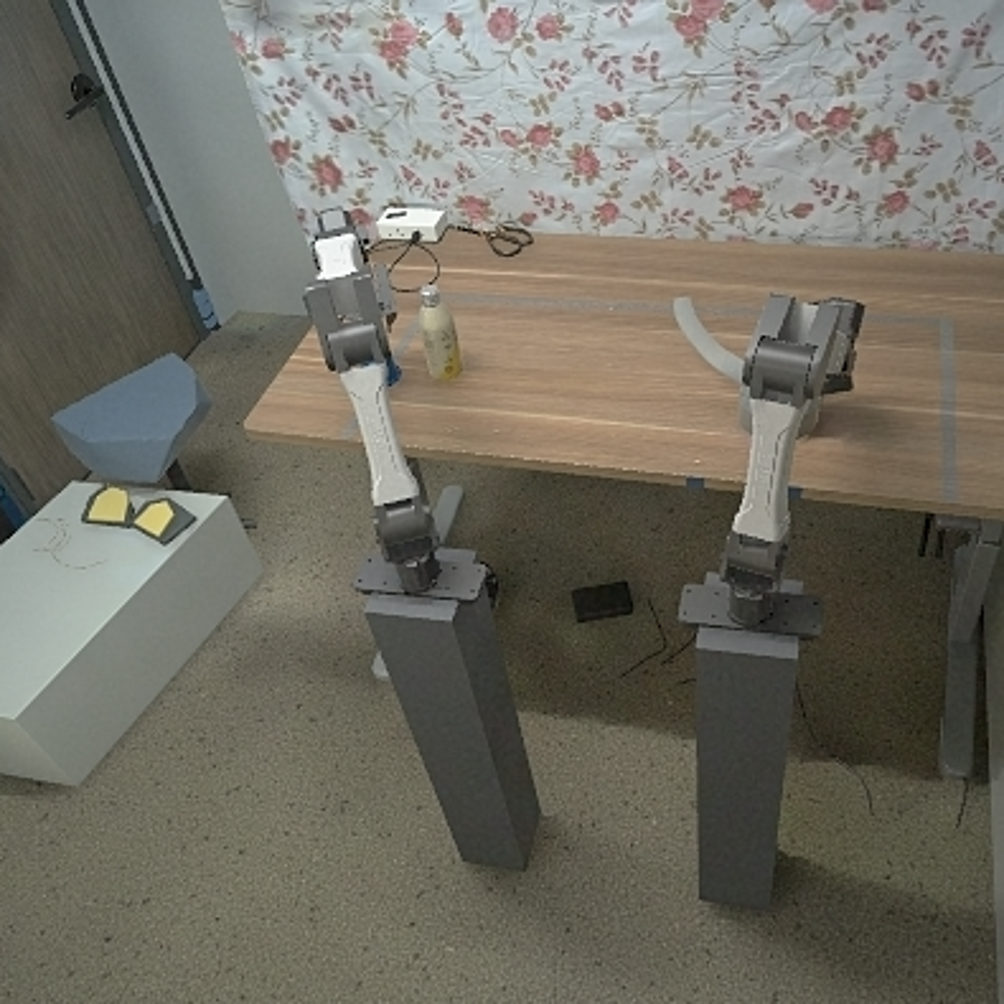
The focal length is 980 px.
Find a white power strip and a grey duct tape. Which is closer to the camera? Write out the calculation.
White power strip: pixel (430, 230), depth ~ 220.1 cm
Grey duct tape: pixel (728, 364), depth ~ 177.8 cm
Depths: 177.8 < 220.1
Closer: grey duct tape
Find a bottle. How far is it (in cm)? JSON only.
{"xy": [440, 334], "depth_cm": 178.3}
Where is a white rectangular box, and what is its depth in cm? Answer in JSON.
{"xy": [16, 674], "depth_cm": 217.2}
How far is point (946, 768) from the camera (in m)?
2.10
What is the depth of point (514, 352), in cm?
190.1
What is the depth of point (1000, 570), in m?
2.26
